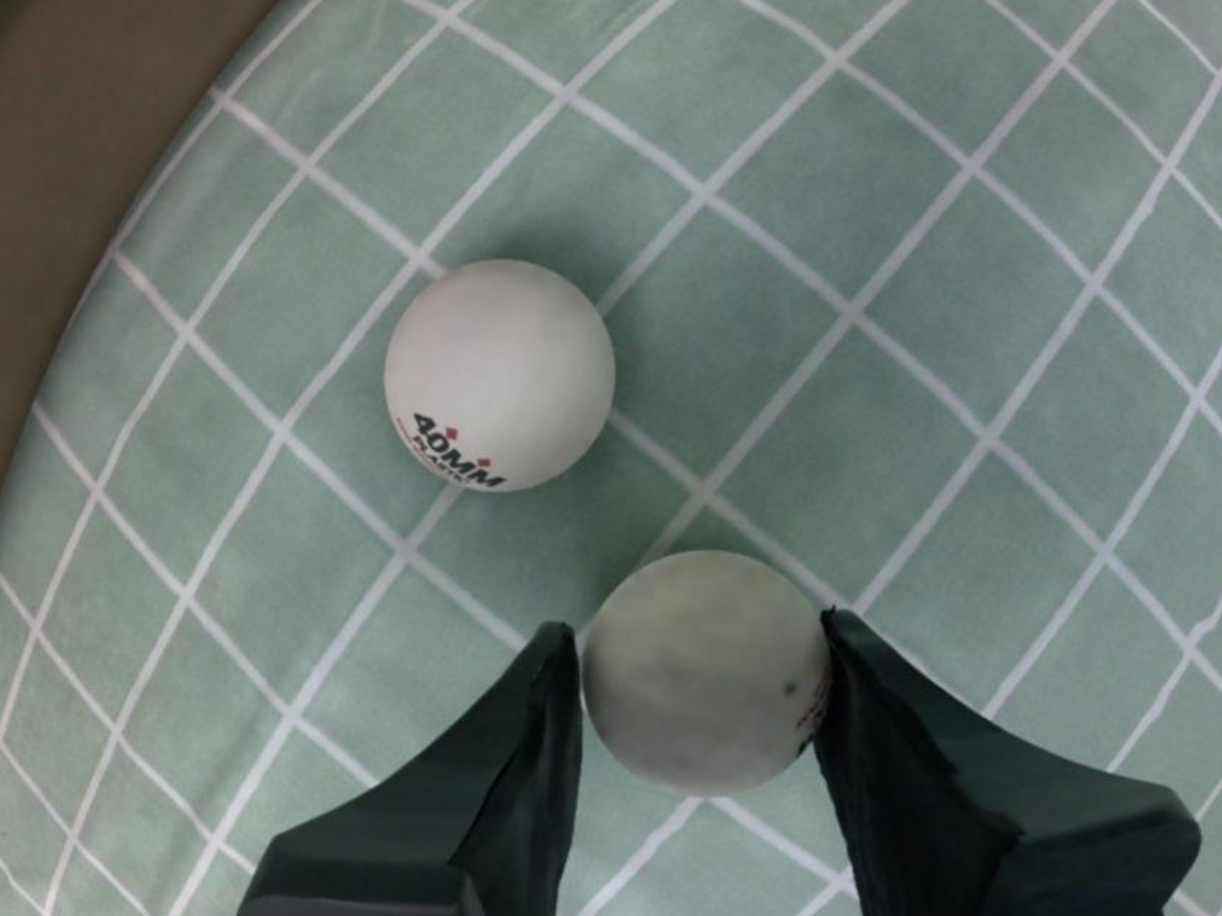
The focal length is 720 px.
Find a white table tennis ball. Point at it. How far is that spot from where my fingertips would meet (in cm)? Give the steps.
Where the fingertips would meet: pixel (704, 659), depth ≈ 12.0 cm
White table tennis ball: pixel (741, 692), depth ≈ 9.5 cm
Ahead = object depth - fingertip depth = 9.5 - 12.0 = -2.5 cm
Right of the fingertips ≈ 0.5 cm
Down from the fingertips ≈ -0.1 cm
Distance = √(ahead² + right² + down²) = √((-2.5)² + 0.5² + (-0.1)²) = 2.6 cm
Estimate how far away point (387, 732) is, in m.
0.140
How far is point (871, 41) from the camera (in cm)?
14.2
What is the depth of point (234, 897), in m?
0.139
